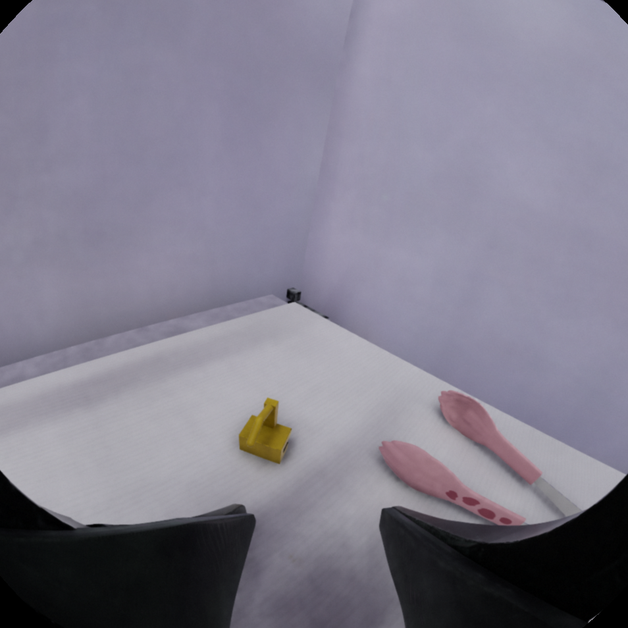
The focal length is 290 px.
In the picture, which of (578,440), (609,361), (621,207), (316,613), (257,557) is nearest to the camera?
(316,613)

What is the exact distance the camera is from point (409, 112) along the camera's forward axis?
283 millimetres

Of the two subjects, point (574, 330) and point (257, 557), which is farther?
point (574, 330)

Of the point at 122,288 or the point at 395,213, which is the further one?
the point at 395,213

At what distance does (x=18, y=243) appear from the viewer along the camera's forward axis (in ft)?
0.512

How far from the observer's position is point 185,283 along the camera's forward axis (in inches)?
12.61

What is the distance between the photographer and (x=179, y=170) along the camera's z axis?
252 millimetres

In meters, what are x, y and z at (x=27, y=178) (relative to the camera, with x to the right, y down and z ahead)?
(-0.249, -0.113, 0.139)

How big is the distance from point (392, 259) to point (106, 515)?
0.380m

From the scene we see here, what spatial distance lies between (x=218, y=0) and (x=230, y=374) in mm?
395

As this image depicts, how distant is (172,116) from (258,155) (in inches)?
4.81

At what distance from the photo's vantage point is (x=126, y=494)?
0.126 meters

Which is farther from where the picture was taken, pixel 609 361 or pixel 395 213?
pixel 395 213

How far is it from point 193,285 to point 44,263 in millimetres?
181

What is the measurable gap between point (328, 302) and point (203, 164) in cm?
26.8

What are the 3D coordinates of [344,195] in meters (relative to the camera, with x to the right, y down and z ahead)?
(0.043, -0.166, 0.379)

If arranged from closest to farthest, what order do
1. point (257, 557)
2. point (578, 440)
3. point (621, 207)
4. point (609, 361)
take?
point (257, 557), point (621, 207), point (609, 361), point (578, 440)

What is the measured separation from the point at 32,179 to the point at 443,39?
0.474m

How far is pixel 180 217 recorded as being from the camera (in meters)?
0.279

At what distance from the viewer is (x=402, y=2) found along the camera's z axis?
0.220m

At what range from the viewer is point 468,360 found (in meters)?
0.309

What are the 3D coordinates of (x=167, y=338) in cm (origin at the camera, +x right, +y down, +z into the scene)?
(-16.0, 2.7, 28.7)

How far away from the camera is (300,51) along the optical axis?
0.268 meters
